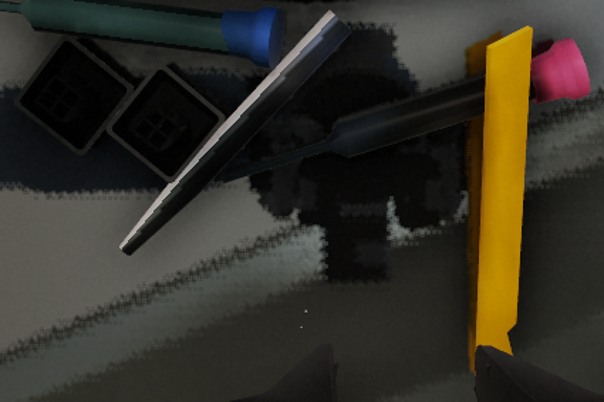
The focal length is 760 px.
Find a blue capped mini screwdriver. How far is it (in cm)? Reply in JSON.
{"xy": [141, 24], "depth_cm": 13.9}
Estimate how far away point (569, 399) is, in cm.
7.6
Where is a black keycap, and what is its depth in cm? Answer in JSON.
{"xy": [165, 134], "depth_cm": 13.9}
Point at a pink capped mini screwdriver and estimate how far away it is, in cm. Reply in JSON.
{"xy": [451, 107], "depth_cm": 14.2}
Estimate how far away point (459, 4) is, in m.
0.15
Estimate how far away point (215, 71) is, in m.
0.15
